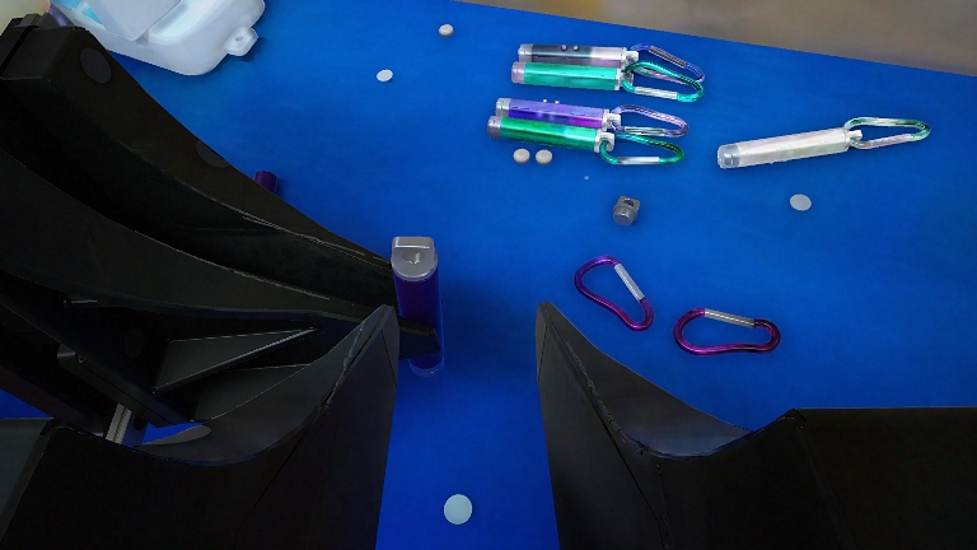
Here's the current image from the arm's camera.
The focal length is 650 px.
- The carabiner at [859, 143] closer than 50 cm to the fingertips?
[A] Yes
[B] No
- [A] Yes
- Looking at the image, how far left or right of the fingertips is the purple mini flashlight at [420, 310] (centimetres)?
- left: 1.4 cm
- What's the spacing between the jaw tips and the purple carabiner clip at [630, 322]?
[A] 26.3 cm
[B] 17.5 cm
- [B] 17.5 cm
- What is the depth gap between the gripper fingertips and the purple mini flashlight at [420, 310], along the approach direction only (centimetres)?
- 2.1 cm
